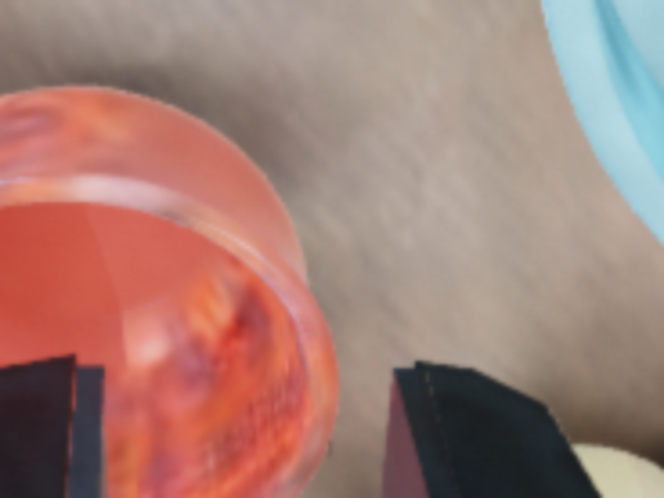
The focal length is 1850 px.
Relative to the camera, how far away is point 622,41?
9.6cm

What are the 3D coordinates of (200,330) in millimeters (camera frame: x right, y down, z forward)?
(-13, 8, 186)

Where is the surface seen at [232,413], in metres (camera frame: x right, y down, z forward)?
(-0.010, 0.016, 0.180)

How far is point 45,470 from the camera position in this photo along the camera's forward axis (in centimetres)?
14.1

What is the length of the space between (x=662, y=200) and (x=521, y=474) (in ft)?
0.17

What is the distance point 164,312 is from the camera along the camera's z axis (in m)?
0.19

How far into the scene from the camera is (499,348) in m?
0.20

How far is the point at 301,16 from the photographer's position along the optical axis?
176 mm

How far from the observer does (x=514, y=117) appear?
184 mm

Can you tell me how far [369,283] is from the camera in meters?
0.20

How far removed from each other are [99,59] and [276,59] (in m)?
0.02

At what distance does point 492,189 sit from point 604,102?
3.89 inches

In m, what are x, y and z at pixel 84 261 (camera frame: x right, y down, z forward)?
(-0.025, 0.001, 0.189)

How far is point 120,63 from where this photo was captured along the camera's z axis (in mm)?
177

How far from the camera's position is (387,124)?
184mm
